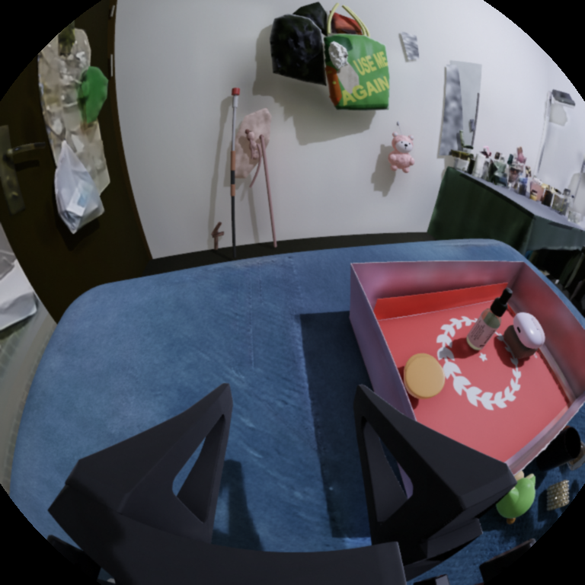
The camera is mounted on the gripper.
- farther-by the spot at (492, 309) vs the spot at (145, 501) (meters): 0.164
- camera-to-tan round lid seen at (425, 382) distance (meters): 0.174
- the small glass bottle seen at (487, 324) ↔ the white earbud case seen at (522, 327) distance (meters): 0.070
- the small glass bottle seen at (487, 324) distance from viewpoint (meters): 0.200
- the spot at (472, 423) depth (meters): 0.161
